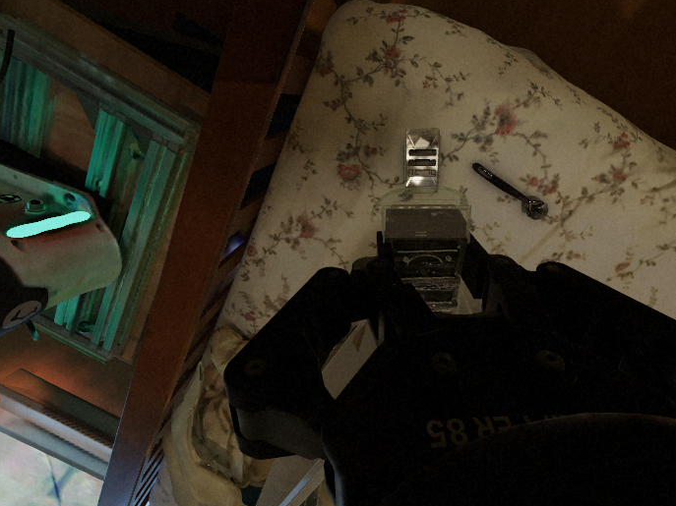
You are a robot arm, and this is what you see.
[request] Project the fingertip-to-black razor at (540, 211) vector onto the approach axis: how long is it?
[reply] 22.3 cm.
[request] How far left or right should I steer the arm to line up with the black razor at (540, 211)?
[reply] 21.0 cm right.
